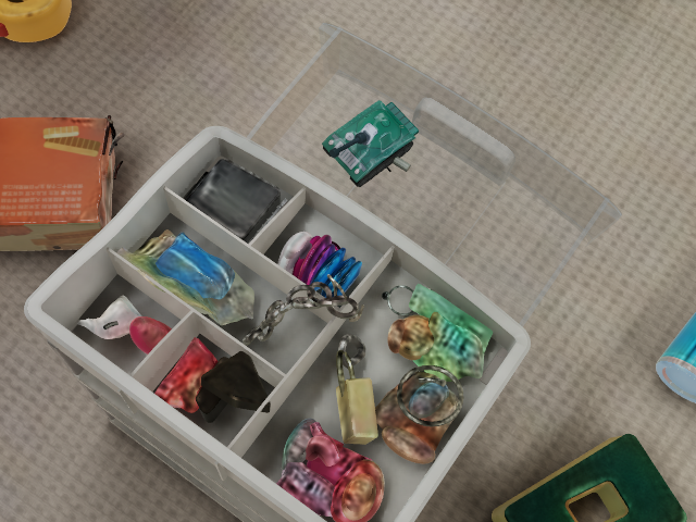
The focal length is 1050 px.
Query: Is the point at 523,131 farther from the camera than the small green toy at 373,127?
A. Yes
B. No
Result: A
Query: Where along the depth axis is the point at 134,179, counting from the camera?
A. 796 mm
B. 3424 mm
C. 384 mm
D. 1651 mm
Result: A
Query: Between the point at 177,274 and the small green toy at 373,127, how far is it?
A. 60 mm
B. 100 mm
C. 166 mm
Result: C
Query: Which of the point at 128,209 and the point at 364,28 is at the front, depth-wise?
A. the point at 128,209
B. the point at 364,28
Result: A
Query: What is the depth value of the point at 13,272?
A. 256 mm
B. 769 mm
C. 444 mm
D. 1331 mm
Result: B
Query: Check: the point at 177,274 nearer than 440 mm to camera?
A. No
B. Yes
Result: A
